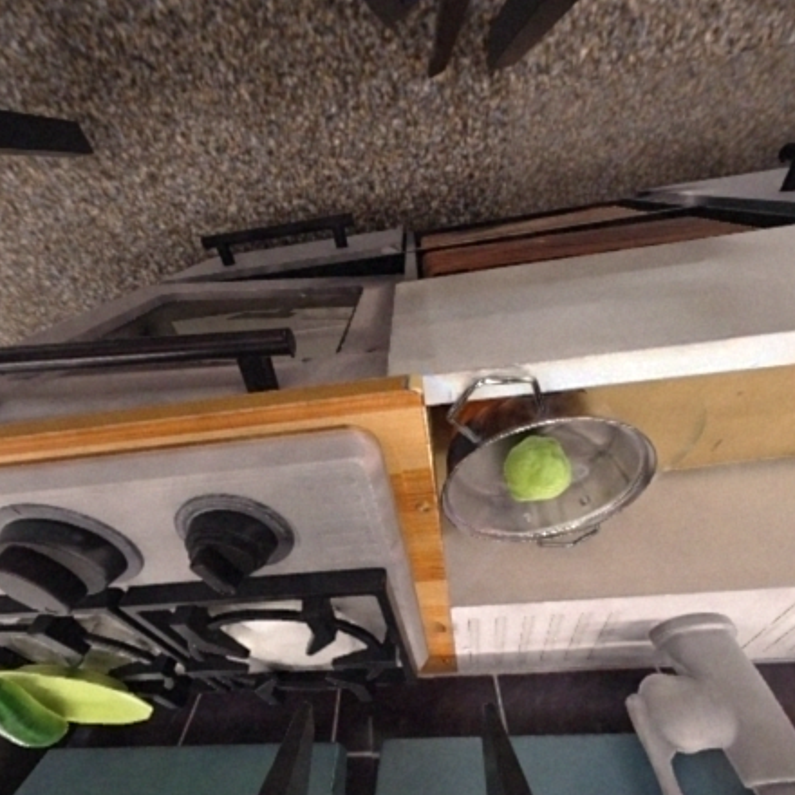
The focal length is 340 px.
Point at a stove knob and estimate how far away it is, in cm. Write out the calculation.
Position in the image: (215, 542)
Edges: (191, 520), (258, 570)
Size in pixels = √((258 − 191)² + (570 − 520)²) = 84 px
True size ≈ 3.2 cm
Depth = focal length × true size / size in pixels = 340 × 3.2 / 84 = 13.0 cm
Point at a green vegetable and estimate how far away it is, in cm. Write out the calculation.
Position in the image: (526, 477)
Edges: (504, 467), (570, 467)
Size in pixels = 570 − 504 = 66 px
True size ≈ 2.9 cm
Depth = focal length × true size / size in pixels = 340 × 2.9 / 66 = 14.9 cm
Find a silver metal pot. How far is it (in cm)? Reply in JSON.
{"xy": [479, 499], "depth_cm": 20.4}
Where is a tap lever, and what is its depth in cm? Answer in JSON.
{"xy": [662, 714], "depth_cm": 18.9}
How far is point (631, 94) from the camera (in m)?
0.445
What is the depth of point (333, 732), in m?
0.263
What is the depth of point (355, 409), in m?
0.120
